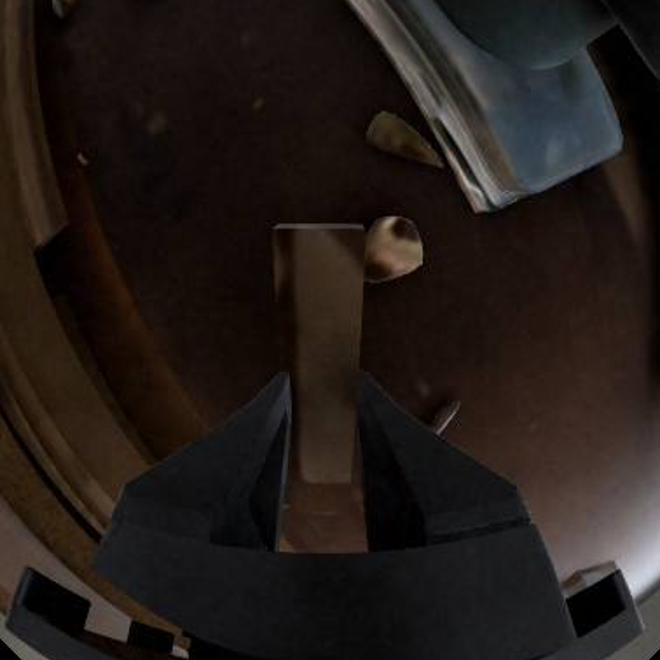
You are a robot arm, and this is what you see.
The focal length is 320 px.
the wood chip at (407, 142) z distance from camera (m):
0.117
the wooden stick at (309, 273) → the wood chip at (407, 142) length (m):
0.076
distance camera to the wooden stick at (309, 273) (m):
0.096
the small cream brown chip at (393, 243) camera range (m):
0.122
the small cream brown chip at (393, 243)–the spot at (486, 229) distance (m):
0.056
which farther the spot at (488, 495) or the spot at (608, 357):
spot at (608, 357)
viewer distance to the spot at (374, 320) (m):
0.153
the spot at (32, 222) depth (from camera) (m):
0.091
